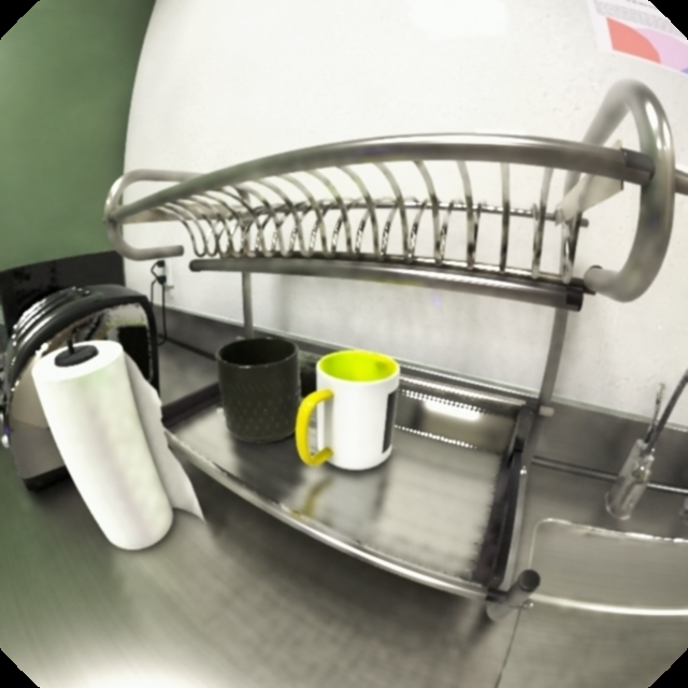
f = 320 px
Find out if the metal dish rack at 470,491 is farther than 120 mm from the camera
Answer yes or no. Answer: yes
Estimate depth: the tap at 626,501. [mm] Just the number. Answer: 237
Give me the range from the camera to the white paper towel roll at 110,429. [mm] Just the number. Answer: 195
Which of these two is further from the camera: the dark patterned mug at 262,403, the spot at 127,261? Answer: spot at 127,261
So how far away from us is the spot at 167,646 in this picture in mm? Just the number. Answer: 138
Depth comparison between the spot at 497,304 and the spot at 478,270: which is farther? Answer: spot at 497,304
